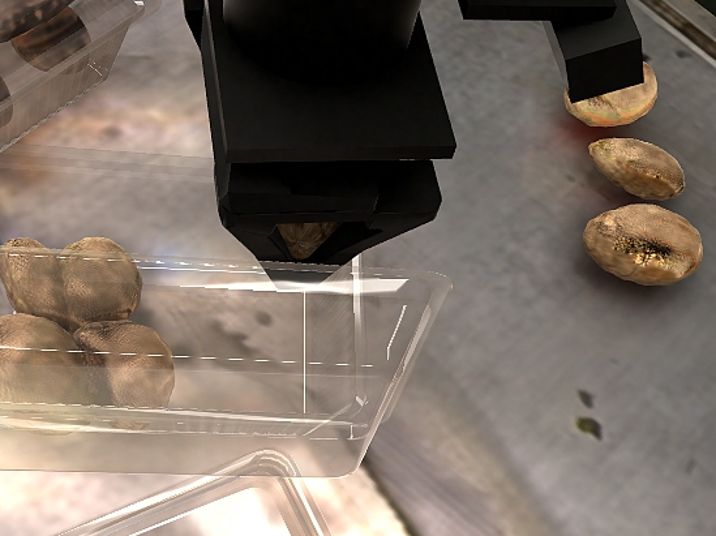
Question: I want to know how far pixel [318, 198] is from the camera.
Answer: 33.2 cm.

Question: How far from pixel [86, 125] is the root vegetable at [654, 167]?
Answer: 26.7 cm.

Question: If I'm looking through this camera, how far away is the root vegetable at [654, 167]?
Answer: 54.0 cm.

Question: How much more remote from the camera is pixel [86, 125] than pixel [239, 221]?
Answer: 20.1 cm.

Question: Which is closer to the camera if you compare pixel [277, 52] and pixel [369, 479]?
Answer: Pixel [277, 52].

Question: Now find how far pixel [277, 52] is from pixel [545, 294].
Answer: 24.6 cm.

